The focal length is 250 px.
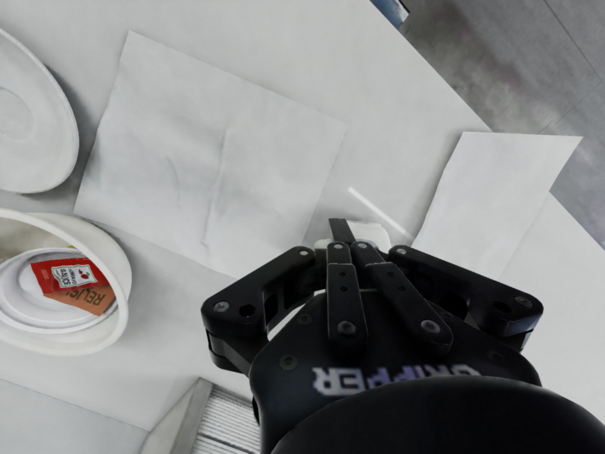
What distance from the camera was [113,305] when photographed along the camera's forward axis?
25.2cm

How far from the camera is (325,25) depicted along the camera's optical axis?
0.575 ft

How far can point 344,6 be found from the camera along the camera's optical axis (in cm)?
17.1

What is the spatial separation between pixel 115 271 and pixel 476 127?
32.9 centimetres

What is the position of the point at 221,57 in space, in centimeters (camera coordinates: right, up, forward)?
(-6.1, 12.7, 18.3)

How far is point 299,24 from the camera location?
175 mm

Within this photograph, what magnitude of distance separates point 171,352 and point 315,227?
249 millimetres

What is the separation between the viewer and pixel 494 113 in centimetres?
97.3

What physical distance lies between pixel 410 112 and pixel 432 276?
148 millimetres

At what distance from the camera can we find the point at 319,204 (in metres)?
0.23

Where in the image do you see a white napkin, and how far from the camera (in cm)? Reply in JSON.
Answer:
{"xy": [269, 157], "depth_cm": 21.2}

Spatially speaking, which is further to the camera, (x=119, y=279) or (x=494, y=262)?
(x=494, y=262)

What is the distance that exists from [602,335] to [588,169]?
47.94 inches

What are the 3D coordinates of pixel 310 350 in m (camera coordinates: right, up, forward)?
(0.002, -0.037, 0.074)

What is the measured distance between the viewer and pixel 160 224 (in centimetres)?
23.8

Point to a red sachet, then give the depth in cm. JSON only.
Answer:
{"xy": [49, 279], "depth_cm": 22.2}

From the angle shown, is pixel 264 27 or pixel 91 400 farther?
pixel 91 400

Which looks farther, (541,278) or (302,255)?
(541,278)

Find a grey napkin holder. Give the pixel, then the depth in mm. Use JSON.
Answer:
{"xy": [182, 424], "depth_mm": 281}

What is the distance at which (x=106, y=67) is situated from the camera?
185 millimetres
